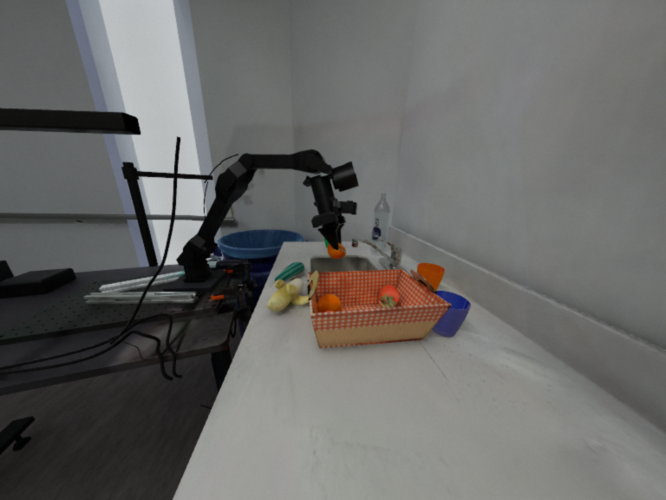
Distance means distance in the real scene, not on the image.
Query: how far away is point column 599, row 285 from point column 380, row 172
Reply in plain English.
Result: About 99.5 centimetres apart.
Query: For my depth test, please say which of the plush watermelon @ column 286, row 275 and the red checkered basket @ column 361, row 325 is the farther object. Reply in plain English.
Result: The farther one is the plush watermelon.
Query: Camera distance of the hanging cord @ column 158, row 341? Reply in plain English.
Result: I'd estimate 43.1 centimetres.
